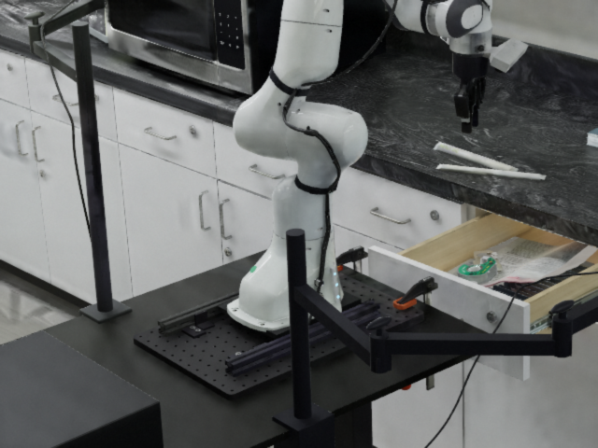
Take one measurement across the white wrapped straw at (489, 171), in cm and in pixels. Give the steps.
Physical size ~ 23.6 cm
Endpoints: (437, 166), (544, 177)
Size in pixels = sqrt((544 - 437)**2 + (177 - 166)**2) = 108 px
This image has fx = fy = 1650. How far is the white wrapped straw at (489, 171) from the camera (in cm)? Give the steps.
Depth = focal length * physical size / size in pixels = 1650 * 23.6 / 108 = 360.6 cm
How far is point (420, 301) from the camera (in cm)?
327.2
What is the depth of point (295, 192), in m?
2.959
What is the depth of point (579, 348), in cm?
339.2
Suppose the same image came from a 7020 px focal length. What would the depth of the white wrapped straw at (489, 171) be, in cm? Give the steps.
Depth = focal length * physical size / size in pixels = 7020 * 23.6 / 108 = 1534.0 cm
